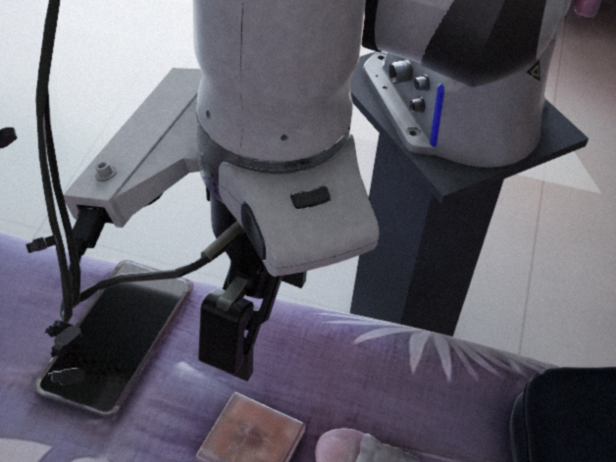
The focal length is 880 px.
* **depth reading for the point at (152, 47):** 1.79 meters
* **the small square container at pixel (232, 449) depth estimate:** 0.71 meters
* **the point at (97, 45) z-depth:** 1.79 meters
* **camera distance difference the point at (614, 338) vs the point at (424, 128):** 0.42 meters
